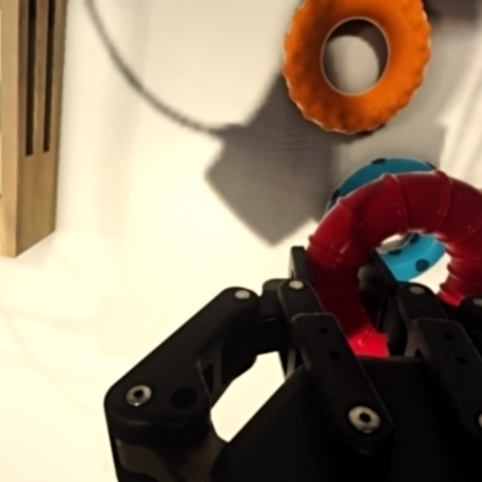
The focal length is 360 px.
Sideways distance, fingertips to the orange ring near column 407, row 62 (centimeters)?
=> That's 5.2 centimeters right.
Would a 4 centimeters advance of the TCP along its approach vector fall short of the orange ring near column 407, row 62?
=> Yes
